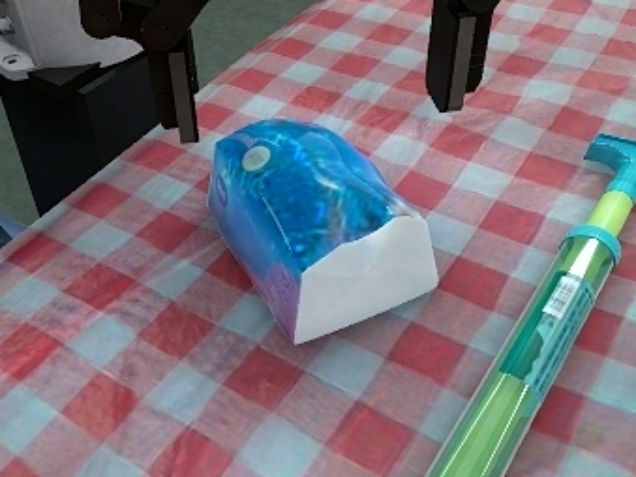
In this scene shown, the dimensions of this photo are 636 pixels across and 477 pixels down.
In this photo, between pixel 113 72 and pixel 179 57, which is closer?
pixel 179 57

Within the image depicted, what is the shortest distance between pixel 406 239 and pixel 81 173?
0.40m

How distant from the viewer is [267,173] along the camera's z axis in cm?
42.1

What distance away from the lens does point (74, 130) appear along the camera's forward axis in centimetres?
66.2

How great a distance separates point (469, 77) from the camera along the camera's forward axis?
0.868ft

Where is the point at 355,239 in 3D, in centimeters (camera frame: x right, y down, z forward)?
(1.8, 0.0, 38.9)

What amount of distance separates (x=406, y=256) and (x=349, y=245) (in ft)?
0.14

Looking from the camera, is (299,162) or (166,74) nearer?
(166,74)

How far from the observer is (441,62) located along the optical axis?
0.26 metres

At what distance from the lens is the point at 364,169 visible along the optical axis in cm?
44.0

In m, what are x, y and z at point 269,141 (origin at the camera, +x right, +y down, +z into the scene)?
(-0.029, -0.057, 0.438)

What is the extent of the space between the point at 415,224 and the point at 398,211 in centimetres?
1.4

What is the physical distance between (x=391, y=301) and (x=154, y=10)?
0.25 meters

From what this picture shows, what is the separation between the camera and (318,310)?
0.40m

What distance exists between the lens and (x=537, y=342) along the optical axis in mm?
379

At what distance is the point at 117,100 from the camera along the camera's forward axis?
655 mm
